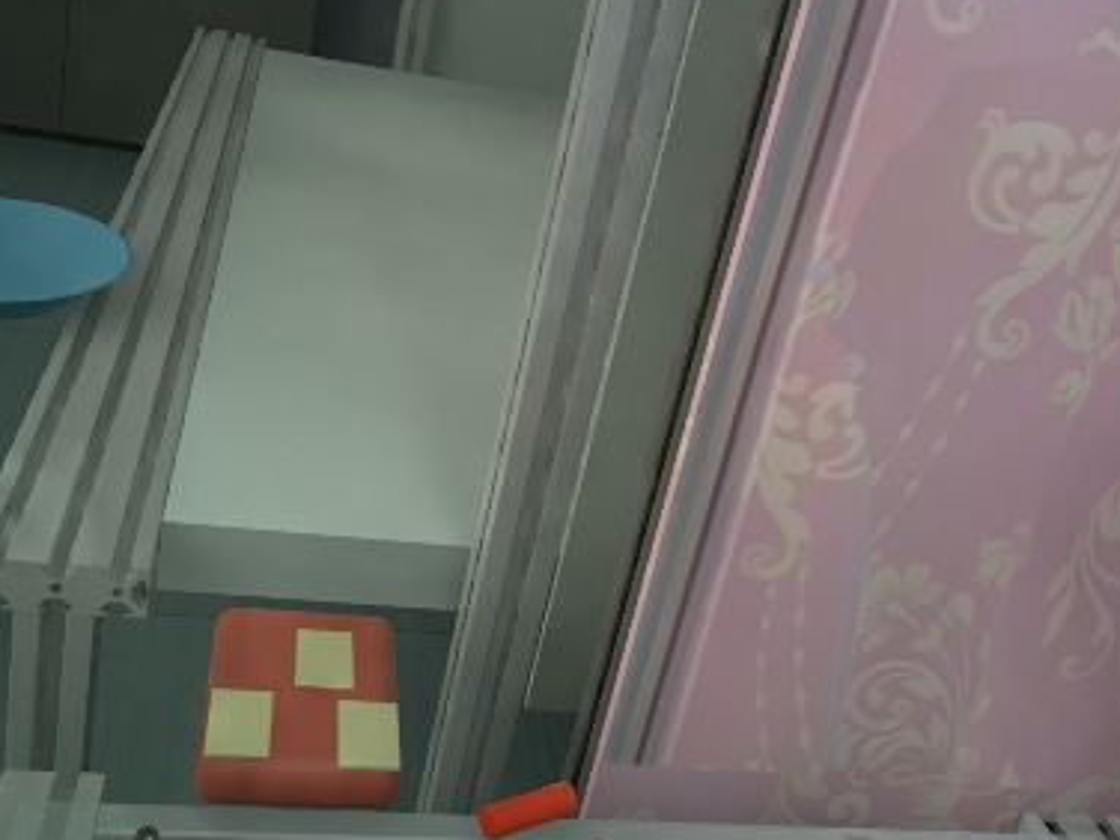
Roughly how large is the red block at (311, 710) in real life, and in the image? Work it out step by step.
True span ~ 8.2 cm
Opposite edges: (205, 704), (398, 715)
Apparent span = sqrt((398 - 205)**2 + (715 - 704)**2) = 193 px
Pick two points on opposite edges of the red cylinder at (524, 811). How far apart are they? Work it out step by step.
True span ~ 4.3 cm
Opposite edges: (479, 827), (574, 795)
Apparent span = sqrt((574 - 479)**2 + (827 - 795)**2) = 100 px
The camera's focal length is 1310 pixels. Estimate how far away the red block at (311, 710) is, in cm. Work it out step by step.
Distance = focal length * true span / apparent span = 1310 * 8.2 / 193 = 55.7 cm
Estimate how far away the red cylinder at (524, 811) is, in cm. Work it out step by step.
Distance = focal length * true span / apparent span = 1310 * 4.3 / 100 = 56.3 cm
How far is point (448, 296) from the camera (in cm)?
109.1
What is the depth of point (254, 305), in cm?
99.3
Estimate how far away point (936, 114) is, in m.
0.493
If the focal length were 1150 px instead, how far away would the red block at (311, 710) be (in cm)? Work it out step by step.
Distance = focal length * true span / apparent span = 1150 * 8.2 / 193 = 48.9 cm
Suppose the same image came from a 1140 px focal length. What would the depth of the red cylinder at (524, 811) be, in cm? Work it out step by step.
Distance = focal length * true span / apparent span = 1140 * 4.3 / 100 = 49.0 cm
